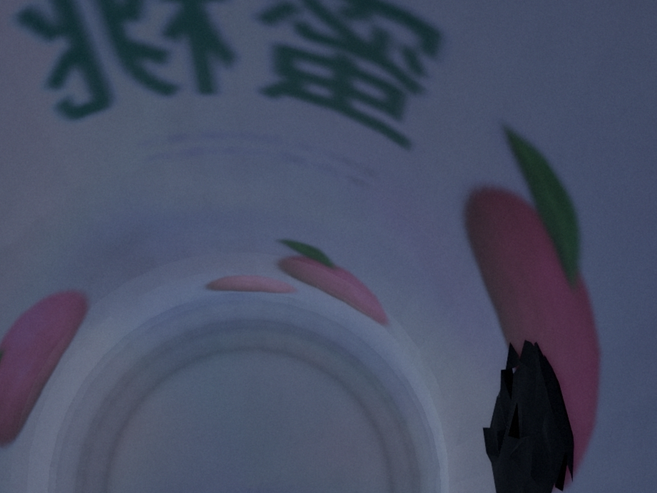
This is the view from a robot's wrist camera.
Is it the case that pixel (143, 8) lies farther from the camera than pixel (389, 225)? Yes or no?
No
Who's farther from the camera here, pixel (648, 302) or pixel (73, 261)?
Pixel (73, 261)
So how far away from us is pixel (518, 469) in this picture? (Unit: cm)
Approx. 9.0 cm
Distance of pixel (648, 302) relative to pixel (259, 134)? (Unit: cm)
Approx. 4.8 cm
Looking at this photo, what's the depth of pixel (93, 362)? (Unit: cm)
Approx. 14.8 cm
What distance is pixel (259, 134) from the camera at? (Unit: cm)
Approx. 9.5 cm
